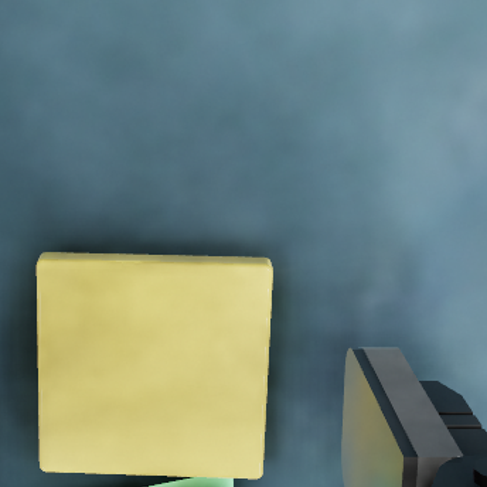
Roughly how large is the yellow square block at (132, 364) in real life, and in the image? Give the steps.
Real span ≈ 3.5 cm
Edge pixels: (38, 362), (267, 368)
Apparent span = √((267 - 38)² + (368 - 362)²) = 229 px
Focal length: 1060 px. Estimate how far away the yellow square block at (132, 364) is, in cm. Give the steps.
Depth = focal length · real span / apparent span = 1060 · 3.5 / 229 = 16.2 cm
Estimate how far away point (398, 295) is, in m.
0.163
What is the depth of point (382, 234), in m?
0.161
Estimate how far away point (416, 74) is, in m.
0.154
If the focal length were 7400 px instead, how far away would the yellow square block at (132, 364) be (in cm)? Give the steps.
Depth = focal length · real span / apparent span = 7400 · 3.5 / 229 = 113.1 cm
